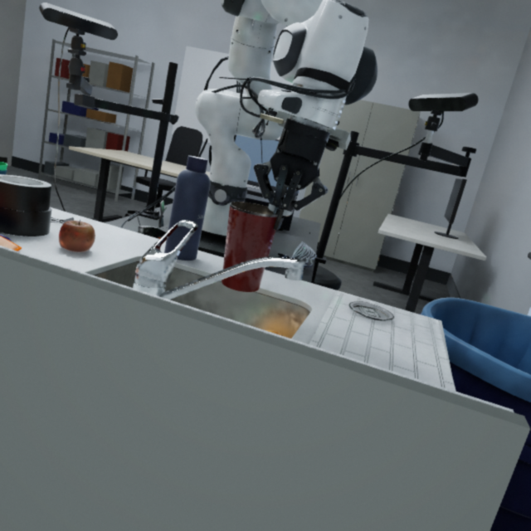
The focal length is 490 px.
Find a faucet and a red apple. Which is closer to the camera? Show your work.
Faucet: pixel (156, 265), depth: about 66.5 cm
Red apple: pixel (78, 236), depth: about 93.3 cm
Depths: 66.5 < 93.3
Answer: faucet
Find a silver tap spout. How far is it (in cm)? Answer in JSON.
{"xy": [294, 267], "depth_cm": 61.1}
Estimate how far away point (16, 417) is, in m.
0.57
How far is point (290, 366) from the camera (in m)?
0.46
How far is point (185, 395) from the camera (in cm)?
49.8
